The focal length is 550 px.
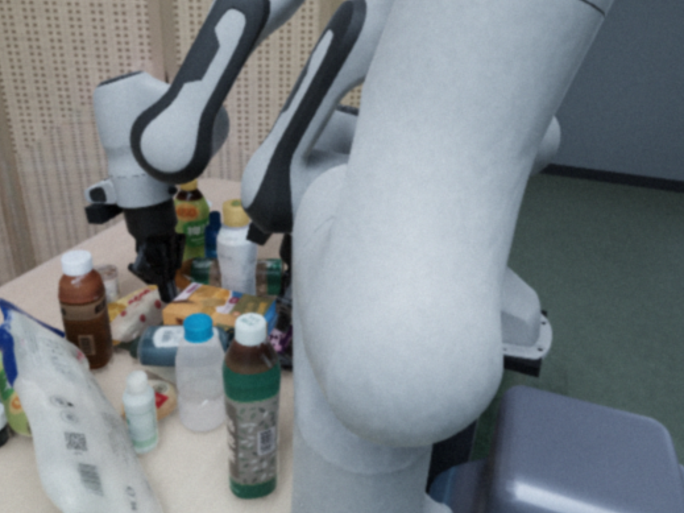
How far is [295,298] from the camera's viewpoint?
42.7cm

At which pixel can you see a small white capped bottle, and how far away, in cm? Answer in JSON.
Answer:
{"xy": [144, 430], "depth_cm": 64.8}

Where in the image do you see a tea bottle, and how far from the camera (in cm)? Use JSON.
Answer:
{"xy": [244, 405], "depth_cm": 55.0}

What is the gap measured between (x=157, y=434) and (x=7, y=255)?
1.35 metres

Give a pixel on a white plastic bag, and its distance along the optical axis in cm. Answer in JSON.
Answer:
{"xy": [69, 447], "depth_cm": 53.7}

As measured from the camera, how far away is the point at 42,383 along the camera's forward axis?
593 mm

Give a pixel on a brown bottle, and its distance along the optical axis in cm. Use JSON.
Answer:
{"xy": [94, 334], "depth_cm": 75.8}

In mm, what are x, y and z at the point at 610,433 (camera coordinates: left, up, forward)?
(-329, -215, 709)

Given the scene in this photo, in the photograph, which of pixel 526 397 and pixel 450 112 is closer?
pixel 450 112

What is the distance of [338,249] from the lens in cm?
30.1

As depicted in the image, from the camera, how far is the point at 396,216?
286 mm

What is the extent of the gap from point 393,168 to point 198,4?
138.0 cm

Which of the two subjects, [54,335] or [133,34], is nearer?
[54,335]

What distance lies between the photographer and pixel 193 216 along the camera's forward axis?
98.7cm

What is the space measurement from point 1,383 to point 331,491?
0.50m

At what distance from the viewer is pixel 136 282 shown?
1.01 metres

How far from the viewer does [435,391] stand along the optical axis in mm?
267

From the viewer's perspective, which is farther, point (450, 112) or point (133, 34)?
point (133, 34)

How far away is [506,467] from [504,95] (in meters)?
0.51

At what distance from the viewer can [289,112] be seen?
0.53 m

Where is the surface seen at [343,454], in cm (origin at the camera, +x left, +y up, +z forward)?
(0.0, -13.7, 39.4)
